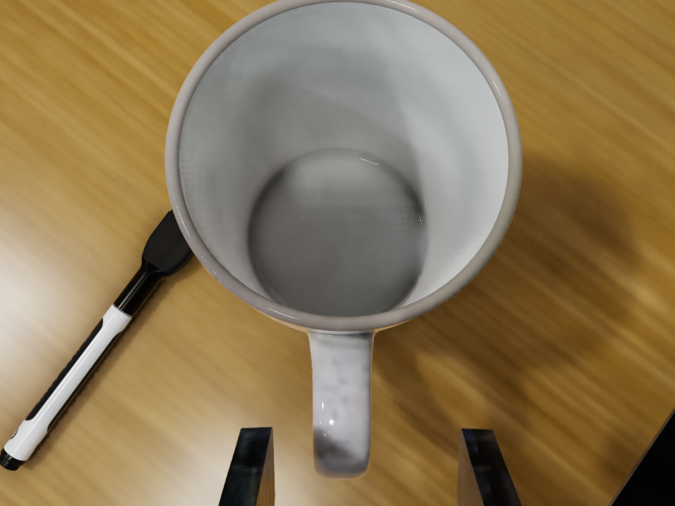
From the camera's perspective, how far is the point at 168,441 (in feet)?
0.868

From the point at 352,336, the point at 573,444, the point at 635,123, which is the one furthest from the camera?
the point at 635,123

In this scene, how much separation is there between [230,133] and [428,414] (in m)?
0.142

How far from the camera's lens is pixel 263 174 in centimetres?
26.3

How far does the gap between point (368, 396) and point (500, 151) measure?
0.238 ft

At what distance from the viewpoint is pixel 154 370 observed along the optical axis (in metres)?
0.269

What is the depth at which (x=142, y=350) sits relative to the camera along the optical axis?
271mm

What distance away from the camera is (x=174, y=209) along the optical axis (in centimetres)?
15.7

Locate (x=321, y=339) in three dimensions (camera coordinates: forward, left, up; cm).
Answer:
(17.1, 0.4, -2.3)

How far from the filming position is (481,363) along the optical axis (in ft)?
0.886

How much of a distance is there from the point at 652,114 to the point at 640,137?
0.041ft

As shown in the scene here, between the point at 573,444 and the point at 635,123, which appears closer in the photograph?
the point at 573,444

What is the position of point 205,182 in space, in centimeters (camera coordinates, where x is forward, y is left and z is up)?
(19.5, 4.0, 2.1)

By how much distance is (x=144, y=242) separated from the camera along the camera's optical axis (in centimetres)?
27.8

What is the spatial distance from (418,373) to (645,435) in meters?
0.097

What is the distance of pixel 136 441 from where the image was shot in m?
0.265

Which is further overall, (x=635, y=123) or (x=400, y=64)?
(x=635, y=123)
